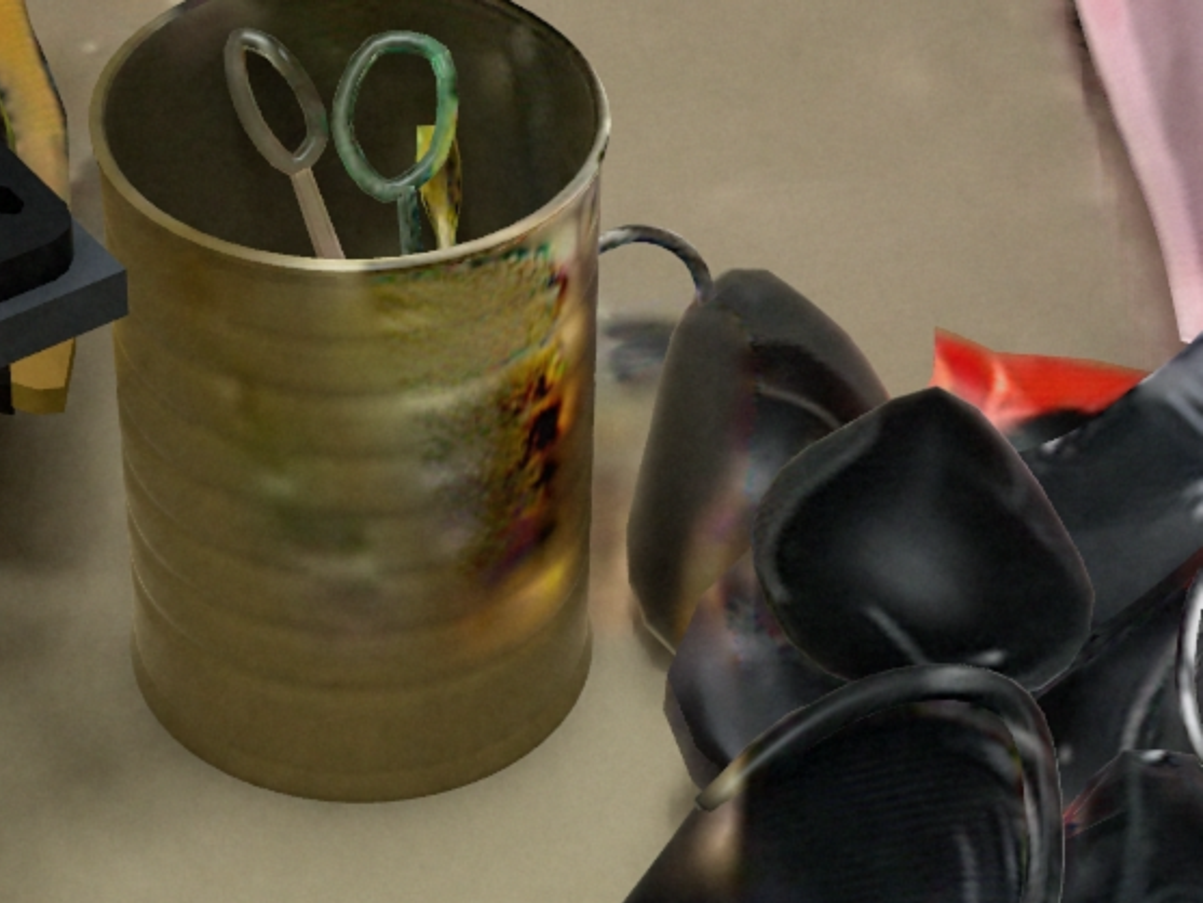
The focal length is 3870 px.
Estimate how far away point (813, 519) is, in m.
0.88
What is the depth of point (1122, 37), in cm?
115.3
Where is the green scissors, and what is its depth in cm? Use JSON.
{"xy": [387, 42], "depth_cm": 93.9}
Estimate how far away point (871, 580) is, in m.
0.87
